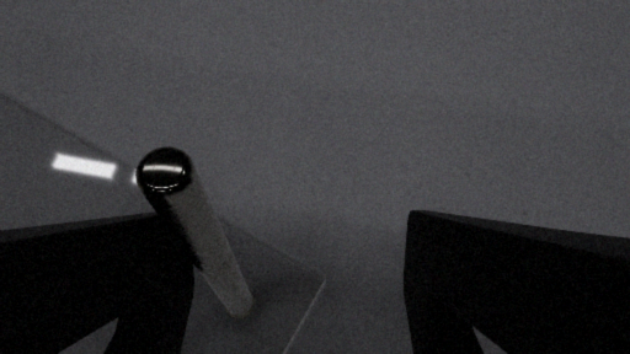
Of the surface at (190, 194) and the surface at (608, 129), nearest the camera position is the surface at (190, 194).
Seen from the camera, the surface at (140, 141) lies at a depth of 5.1 inches.
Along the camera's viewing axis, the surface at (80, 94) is 5.4 inches out.
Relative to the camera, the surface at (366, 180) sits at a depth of 4.9 inches.
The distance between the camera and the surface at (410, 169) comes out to 5.0 inches.
